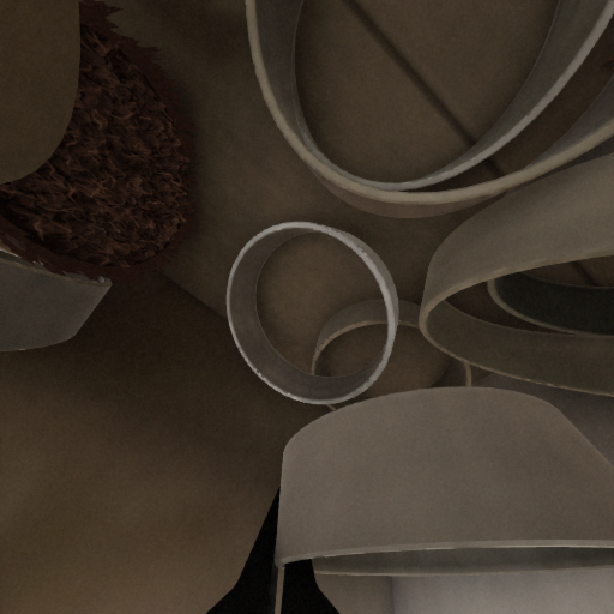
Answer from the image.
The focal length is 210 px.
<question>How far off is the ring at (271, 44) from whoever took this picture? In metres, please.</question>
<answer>Its depth is about 0.058 m.</answer>
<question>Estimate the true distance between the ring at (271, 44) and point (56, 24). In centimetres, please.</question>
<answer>About 4.6 cm, straight-line.</answer>
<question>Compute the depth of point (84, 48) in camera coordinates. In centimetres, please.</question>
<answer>I'd say 6.3 cm.</answer>
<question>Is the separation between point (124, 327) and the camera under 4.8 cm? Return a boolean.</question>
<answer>false</answer>
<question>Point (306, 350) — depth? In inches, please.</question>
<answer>Depth: 6.3 in.</answer>
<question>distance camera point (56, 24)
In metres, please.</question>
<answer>The depth is 0.035 m.</answer>
